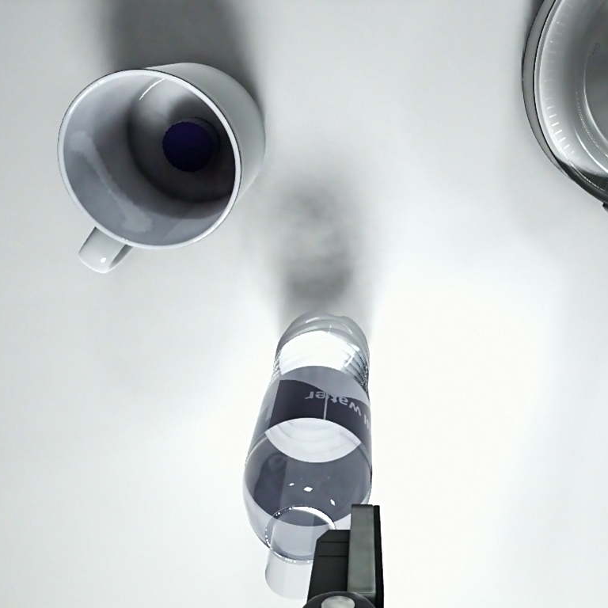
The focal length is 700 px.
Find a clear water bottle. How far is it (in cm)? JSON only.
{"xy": [328, 439], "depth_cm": 32.5}
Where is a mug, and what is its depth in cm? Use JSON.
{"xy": [143, 203], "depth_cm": 40.9}
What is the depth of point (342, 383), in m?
0.379
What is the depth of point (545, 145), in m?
0.420
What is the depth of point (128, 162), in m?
0.425
